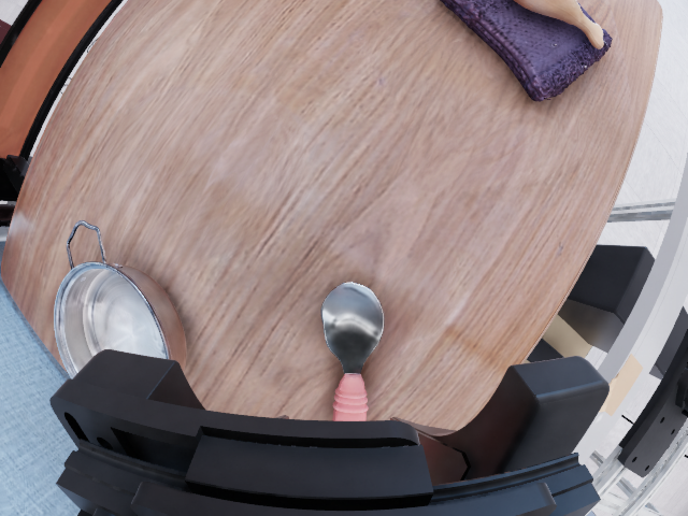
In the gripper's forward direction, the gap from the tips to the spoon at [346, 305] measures 3.5 cm.
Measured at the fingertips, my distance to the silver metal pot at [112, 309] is 16.0 cm.
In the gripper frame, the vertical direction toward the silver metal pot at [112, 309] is up.
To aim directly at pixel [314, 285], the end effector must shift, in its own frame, up.
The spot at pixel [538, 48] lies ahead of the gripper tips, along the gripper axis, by 5.9 cm.
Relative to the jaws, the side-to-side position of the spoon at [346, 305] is 0.4 cm to the right.
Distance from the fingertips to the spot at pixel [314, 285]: 7.3 cm.
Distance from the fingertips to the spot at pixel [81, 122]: 26.7 cm.
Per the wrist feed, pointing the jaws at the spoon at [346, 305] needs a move up.
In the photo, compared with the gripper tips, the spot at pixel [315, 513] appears lower.
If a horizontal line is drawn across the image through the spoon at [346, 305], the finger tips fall below it.
